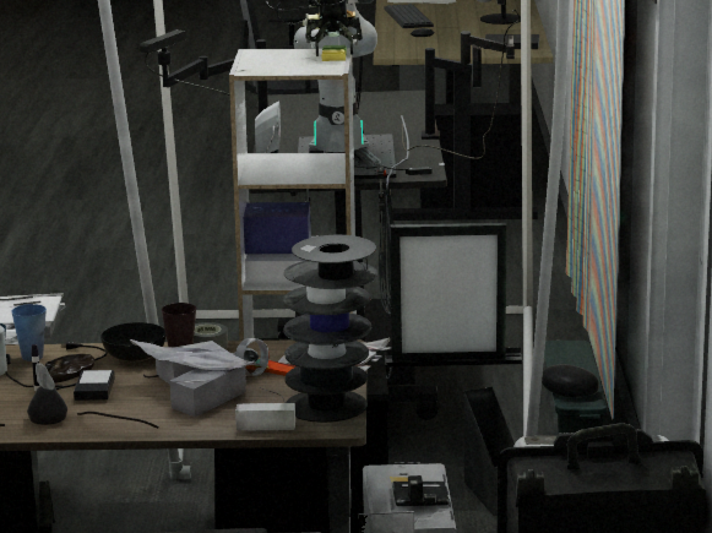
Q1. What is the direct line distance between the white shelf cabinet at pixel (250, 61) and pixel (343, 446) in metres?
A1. 1.2 meters

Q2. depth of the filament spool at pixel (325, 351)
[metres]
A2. 4.7 meters

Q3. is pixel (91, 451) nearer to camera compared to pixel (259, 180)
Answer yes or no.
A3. no

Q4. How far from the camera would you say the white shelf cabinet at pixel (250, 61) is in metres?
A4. 5.3 meters

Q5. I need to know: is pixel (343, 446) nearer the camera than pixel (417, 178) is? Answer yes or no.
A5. yes

